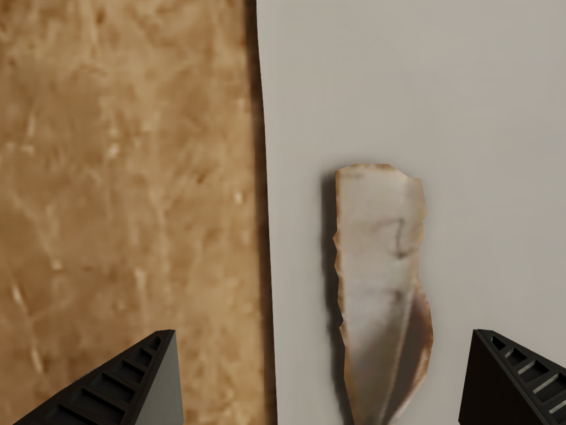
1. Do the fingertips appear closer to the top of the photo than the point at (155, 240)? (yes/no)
no
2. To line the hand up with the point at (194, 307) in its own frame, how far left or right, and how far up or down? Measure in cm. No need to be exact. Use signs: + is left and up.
4, -2
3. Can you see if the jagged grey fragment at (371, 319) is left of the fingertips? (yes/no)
no
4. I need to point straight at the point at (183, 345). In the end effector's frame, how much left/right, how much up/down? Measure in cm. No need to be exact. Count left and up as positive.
5, -3
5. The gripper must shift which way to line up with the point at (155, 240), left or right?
left
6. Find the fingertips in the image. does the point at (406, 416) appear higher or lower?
lower
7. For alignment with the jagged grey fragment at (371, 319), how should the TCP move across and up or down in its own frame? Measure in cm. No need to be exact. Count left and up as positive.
-2, -2
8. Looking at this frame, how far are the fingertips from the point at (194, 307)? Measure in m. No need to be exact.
0.07
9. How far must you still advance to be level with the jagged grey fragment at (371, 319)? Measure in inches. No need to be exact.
2
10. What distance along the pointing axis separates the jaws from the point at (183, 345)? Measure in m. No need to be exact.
0.05
